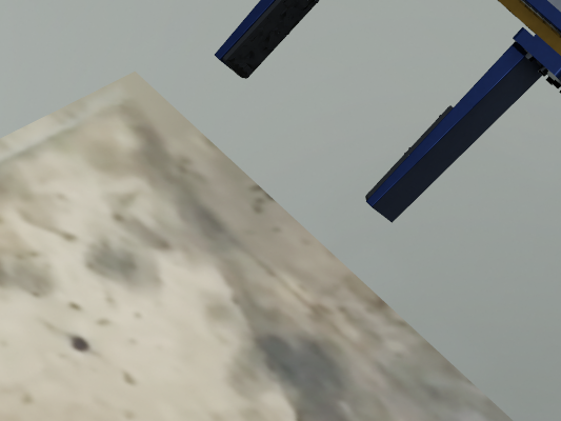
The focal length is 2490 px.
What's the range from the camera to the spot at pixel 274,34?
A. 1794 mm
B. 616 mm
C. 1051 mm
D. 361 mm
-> C
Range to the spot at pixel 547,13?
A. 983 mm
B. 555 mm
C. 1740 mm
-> A
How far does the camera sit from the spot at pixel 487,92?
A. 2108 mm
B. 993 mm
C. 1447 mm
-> B
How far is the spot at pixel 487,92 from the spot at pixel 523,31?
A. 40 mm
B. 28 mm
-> B
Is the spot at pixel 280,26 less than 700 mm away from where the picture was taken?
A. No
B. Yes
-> A
